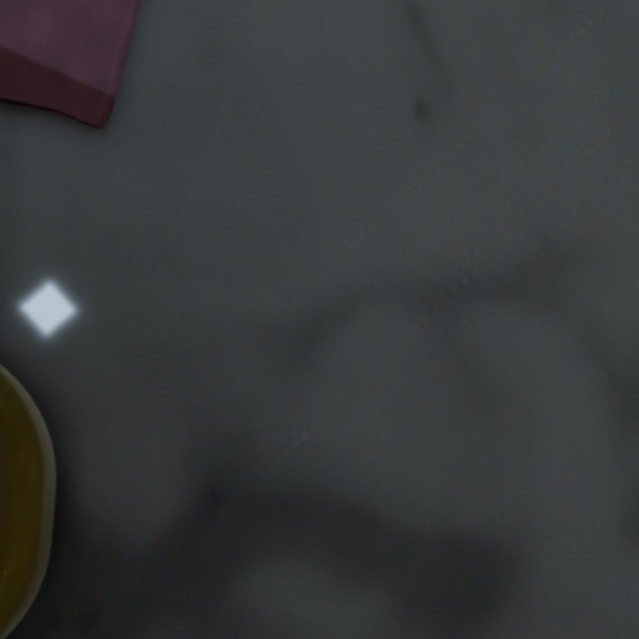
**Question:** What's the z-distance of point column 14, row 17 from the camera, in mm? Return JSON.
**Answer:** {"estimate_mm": 215}

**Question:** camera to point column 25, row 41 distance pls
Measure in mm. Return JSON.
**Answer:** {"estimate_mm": 215}

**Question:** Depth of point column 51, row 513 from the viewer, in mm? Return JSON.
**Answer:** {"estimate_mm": 202}

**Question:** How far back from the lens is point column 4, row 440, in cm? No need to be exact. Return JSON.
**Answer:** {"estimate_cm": 19}

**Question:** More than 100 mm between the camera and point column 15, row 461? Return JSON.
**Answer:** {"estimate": true}

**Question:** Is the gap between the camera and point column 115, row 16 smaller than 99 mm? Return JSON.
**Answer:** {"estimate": false}

